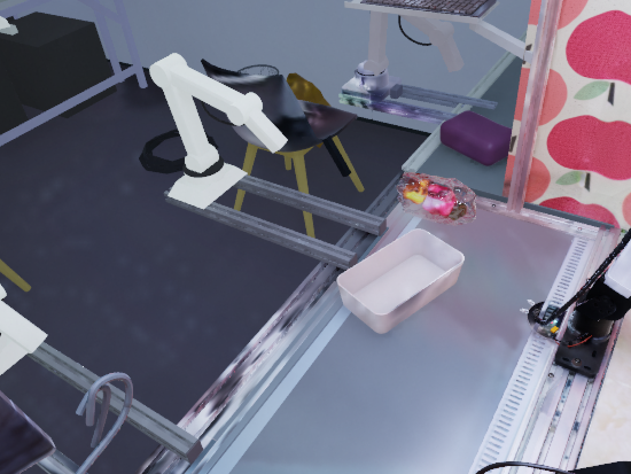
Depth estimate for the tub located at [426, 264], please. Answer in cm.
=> ~118.1 cm.
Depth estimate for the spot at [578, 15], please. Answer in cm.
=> ~102.5 cm.
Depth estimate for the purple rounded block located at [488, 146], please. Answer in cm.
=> ~139.4 cm.
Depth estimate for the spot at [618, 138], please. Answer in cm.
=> ~110.9 cm.
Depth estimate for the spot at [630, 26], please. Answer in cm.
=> ~98.8 cm.
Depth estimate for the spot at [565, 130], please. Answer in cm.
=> ~116.2 cm.
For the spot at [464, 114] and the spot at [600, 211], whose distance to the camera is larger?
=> The spot at [464, 114].
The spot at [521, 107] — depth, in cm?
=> ~118.8 cm.
